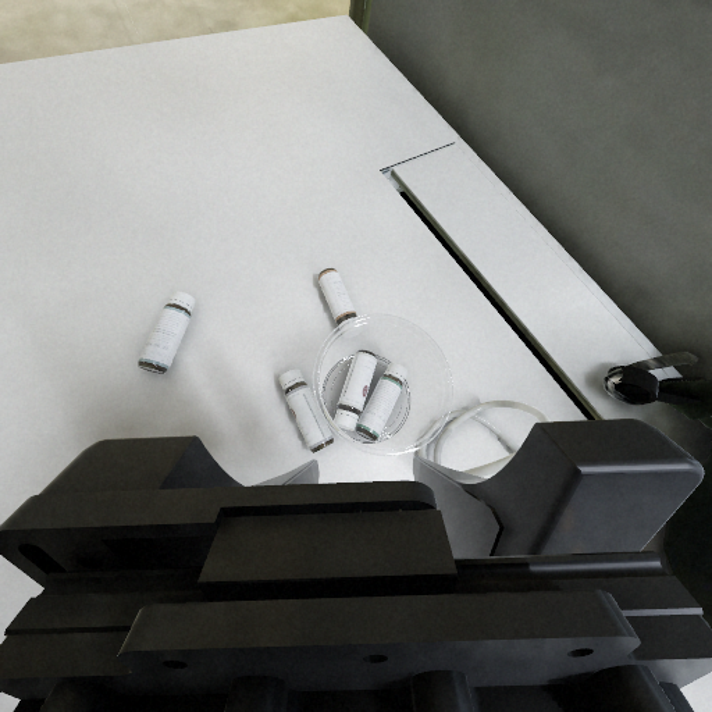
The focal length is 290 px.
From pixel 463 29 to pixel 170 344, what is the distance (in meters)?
0.561

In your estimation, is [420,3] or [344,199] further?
[420,3]

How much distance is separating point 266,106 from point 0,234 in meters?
0.348

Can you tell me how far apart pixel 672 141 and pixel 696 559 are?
418 millimetres

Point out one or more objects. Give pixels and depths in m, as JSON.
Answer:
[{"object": "light grey power cord", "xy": [437, 459], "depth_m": 0.278}, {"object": "white bottle", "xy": [328, 277], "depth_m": 0.314}]

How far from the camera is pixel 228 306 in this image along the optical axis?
12.14 inches

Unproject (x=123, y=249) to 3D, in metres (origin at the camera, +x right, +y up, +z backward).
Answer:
(-0.246, 0.112, -0.308)

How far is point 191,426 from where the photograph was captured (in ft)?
0.870

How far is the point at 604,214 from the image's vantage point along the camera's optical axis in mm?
380

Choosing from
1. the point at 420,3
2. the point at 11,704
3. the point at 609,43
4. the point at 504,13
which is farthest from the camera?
the point at 420,3

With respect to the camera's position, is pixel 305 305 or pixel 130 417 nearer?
pixel 130 417

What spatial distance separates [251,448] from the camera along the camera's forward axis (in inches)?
10.56

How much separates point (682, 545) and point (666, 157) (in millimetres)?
401

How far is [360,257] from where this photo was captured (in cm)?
35.9

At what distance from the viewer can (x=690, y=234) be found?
1.073ft

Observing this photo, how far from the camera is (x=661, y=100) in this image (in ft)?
0.974

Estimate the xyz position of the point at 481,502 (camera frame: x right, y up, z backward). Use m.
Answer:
(0.031, -0.037, -0.073)

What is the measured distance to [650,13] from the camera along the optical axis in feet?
0.907
